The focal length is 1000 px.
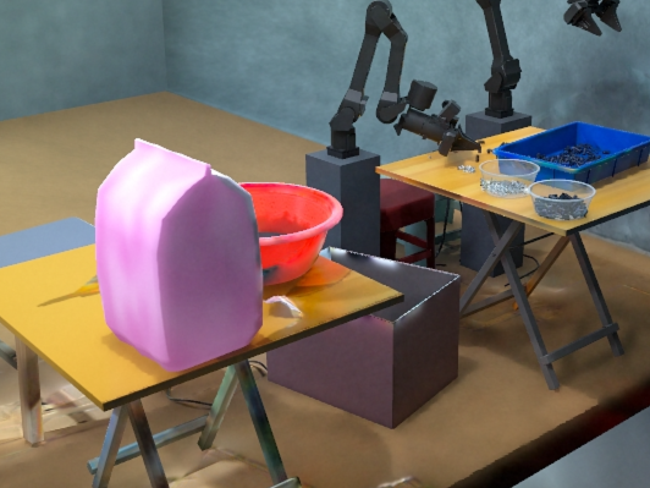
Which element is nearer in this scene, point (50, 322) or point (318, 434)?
point (50, 322)

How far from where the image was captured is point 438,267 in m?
3.181

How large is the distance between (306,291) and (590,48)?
182.7 cm

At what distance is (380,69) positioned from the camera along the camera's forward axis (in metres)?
4.089

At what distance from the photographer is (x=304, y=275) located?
1.895 m

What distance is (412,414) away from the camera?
2365mm

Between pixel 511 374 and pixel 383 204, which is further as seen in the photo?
pixel 383 204

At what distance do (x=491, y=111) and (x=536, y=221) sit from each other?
908 millimetres

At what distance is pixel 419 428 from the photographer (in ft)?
7.571

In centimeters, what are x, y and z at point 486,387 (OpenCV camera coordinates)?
(40.2, 35.5, 247.7)

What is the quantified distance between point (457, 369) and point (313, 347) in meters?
0.390

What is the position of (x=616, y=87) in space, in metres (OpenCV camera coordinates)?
(0.936, -0.502, 3.199)

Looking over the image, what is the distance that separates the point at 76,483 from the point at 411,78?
7.636 feet

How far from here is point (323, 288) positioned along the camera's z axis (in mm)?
1841

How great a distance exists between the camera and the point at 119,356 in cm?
160.3

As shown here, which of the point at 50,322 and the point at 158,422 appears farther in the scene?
the point at 158,422

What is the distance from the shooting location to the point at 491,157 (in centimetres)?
258.7
